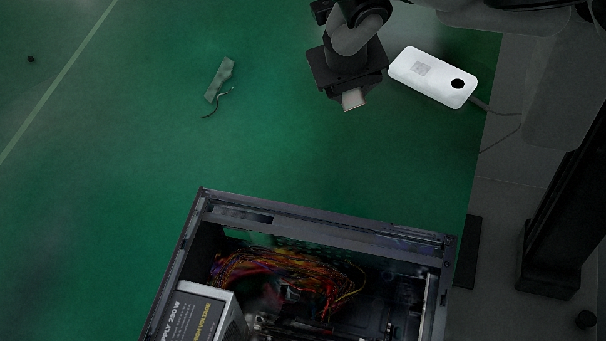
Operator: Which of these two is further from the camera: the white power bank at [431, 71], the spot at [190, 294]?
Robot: the white power bank at [431, 71]
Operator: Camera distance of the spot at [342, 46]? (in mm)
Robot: 773 mm
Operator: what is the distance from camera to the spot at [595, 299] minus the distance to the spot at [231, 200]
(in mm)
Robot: 635 mm
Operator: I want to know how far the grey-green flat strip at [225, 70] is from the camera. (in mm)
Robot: 1169 mm
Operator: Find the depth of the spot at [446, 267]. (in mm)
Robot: 749 mm
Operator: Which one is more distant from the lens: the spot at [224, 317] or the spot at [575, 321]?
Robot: the spot at [575, 321]
